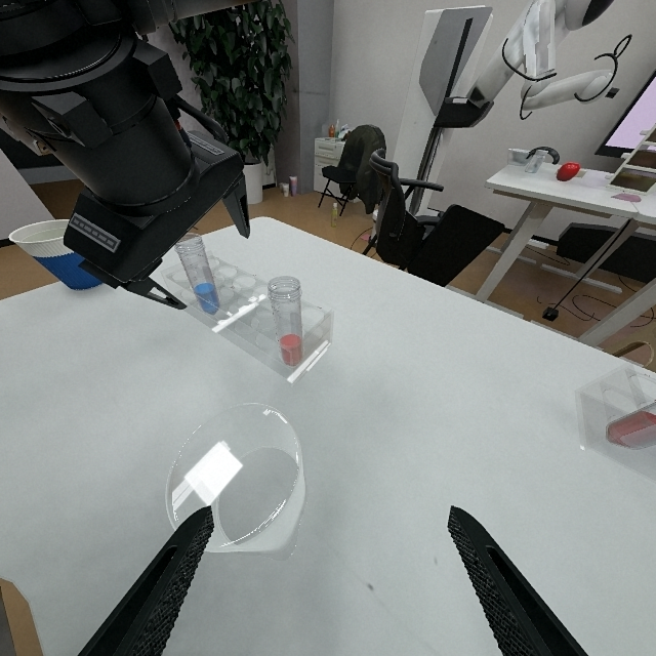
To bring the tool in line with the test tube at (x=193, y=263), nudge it left.
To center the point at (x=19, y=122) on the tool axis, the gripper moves 0.117m left and 0.149m up.
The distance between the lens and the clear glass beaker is 0.111m.
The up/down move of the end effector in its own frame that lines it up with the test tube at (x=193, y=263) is 0.103m up.
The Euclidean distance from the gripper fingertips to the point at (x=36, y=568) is 0.234m.
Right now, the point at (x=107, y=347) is 0.350m from the gripper tips.
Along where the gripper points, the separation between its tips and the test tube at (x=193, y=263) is 0.200m.
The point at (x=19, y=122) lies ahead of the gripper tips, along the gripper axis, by 0.033m.
